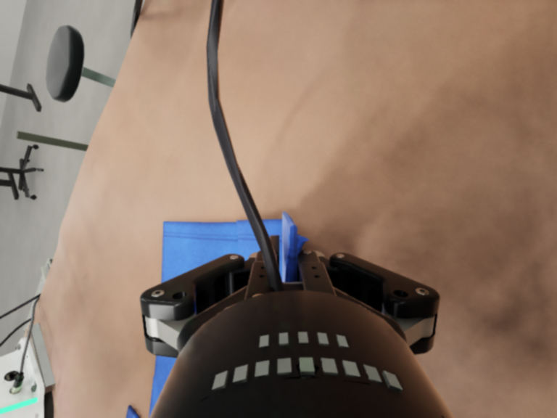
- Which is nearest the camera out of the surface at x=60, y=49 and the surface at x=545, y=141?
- The surface at x=545, y=141.
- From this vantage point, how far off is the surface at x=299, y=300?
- Around 6.9 cm.
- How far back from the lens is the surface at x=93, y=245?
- Around 50.9 cm.
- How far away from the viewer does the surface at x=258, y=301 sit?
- Around 7.2 cm.
